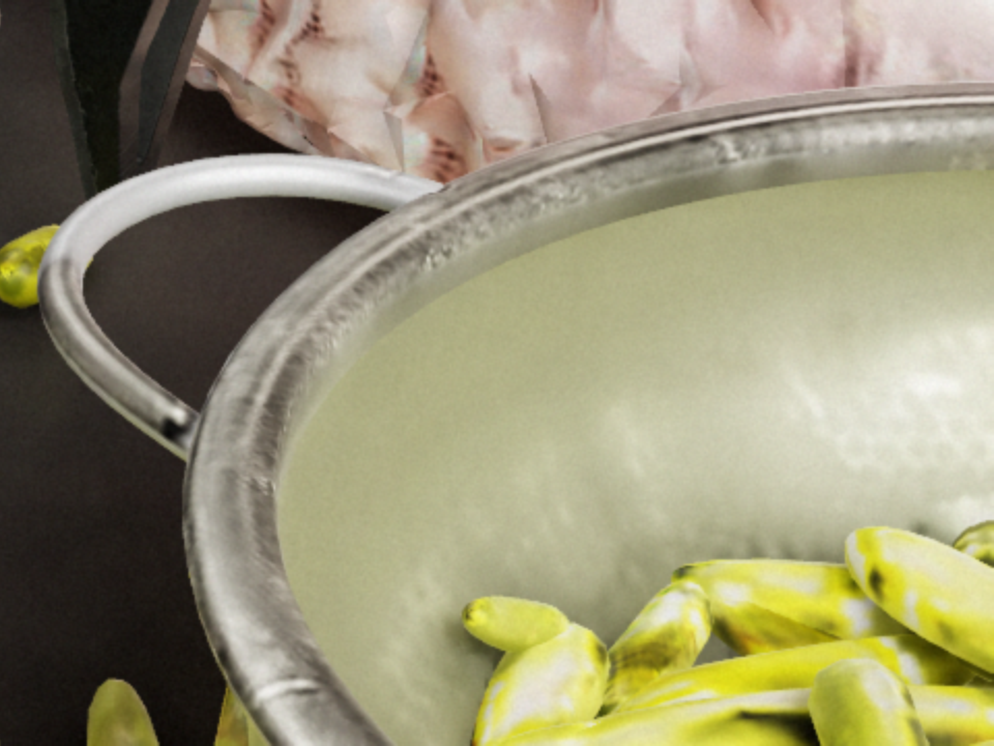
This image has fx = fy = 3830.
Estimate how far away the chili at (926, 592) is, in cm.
51.6
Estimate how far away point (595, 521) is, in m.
0.52
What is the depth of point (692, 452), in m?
0.53
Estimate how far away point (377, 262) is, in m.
0.48
